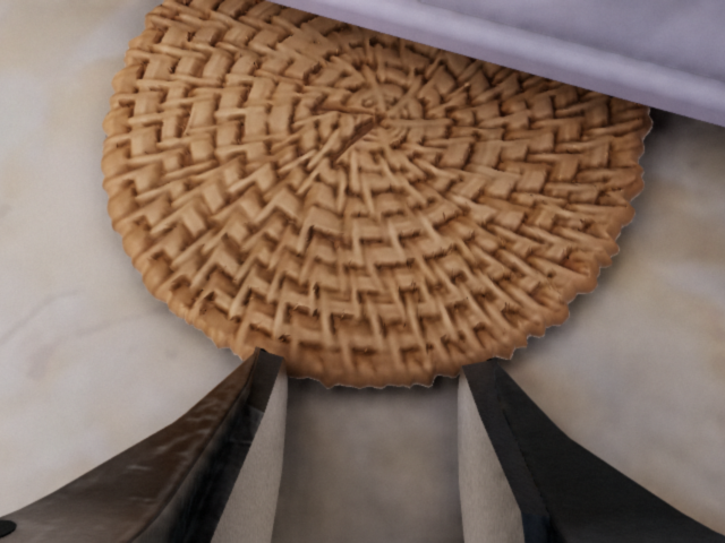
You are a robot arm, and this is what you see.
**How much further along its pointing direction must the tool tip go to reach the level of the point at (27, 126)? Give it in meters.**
0.048 meters

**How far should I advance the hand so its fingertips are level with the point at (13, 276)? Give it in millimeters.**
20 millimeters

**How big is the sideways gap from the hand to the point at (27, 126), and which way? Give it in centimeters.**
6.4 centimeters to the left

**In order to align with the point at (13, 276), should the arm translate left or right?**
Left

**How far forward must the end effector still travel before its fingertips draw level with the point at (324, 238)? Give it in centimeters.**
2.3 centimeters

